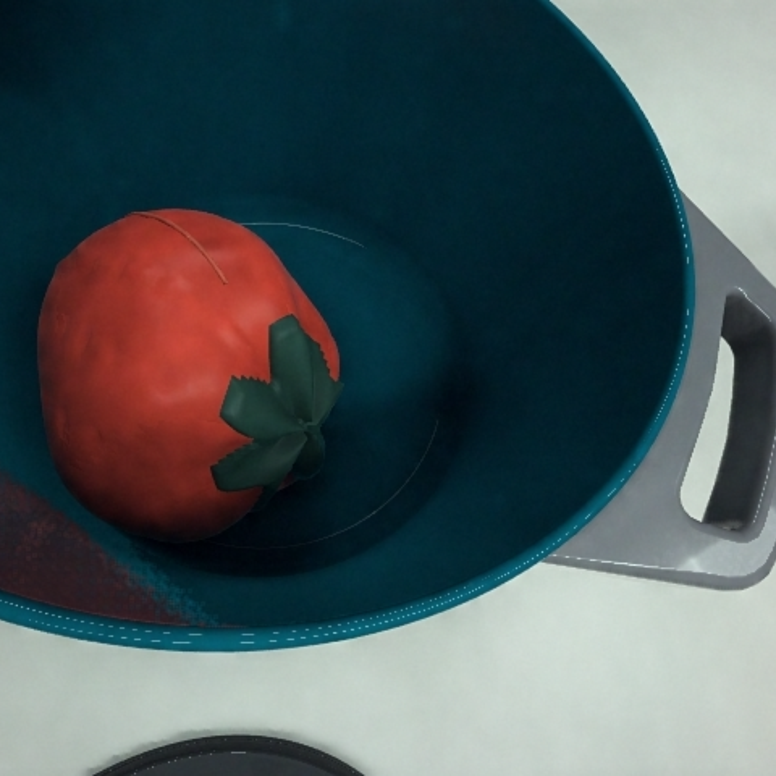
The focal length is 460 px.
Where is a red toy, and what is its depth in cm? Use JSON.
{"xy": [134, 314], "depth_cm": 7.0}
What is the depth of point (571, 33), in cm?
7.7
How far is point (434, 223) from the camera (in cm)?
12.6
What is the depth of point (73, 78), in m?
0.086
